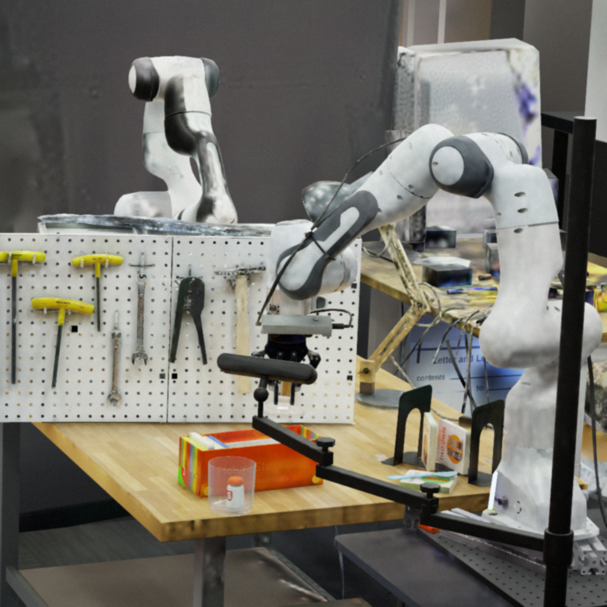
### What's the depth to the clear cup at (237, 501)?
3.99m

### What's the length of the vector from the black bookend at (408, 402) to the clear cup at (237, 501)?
0.53m

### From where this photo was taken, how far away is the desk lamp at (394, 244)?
4.80m

